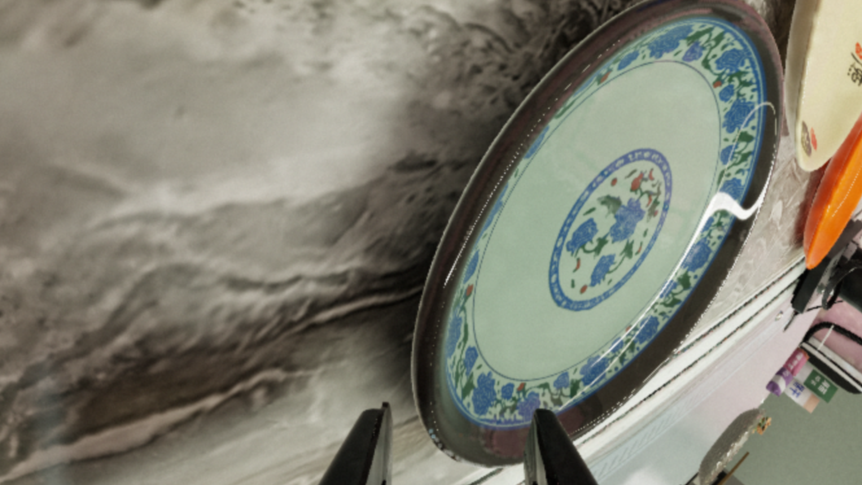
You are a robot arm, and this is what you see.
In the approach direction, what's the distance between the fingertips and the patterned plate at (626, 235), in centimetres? 6.5 centimetres
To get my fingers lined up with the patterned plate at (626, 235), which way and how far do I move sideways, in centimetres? 5.0 centimetres to the right
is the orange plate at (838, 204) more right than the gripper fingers yes
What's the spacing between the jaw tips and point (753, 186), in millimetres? 141 millimetres
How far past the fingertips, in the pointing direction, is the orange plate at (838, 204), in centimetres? 26.5 centimetres
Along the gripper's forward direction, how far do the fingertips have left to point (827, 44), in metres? 0.145 metres
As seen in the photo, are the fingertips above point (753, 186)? no
